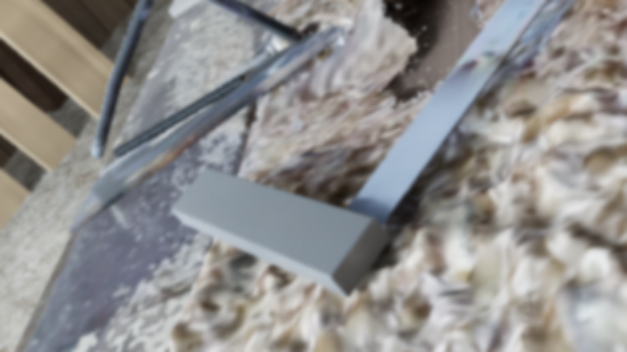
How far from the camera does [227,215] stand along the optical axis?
42.6 centimetres

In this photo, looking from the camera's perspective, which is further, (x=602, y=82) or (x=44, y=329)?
(x=44, y=329)

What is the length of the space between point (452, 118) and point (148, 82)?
0.867 metres

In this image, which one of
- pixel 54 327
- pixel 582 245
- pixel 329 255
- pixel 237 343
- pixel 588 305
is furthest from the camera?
pixel 54 327

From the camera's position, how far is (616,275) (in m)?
0.280

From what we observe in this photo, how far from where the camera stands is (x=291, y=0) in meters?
0.653

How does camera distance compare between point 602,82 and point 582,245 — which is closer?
point 582,245

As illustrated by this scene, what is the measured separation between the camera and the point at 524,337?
0.290 metres

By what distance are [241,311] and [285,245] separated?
0.141 feet

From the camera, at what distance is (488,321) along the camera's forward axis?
1.006ft

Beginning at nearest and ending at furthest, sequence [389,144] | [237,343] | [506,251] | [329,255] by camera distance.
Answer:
[506,251], [329,255], [237,343], [389,144]

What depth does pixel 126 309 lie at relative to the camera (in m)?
0.773

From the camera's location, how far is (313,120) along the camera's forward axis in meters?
0.527

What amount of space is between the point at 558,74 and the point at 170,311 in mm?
431

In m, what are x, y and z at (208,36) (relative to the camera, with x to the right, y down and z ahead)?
(-0.137, -0.180, 1.187)

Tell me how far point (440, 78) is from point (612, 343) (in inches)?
9.27

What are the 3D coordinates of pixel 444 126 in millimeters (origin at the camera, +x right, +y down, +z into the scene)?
(54, -21, 380)

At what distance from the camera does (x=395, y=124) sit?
1.462 ft

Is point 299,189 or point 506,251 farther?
point 299,189

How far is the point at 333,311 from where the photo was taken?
357 mm

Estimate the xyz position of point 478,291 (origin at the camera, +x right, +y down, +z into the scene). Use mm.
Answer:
(56, 39, 321)

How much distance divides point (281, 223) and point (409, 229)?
58mm

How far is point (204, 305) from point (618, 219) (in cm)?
18.7
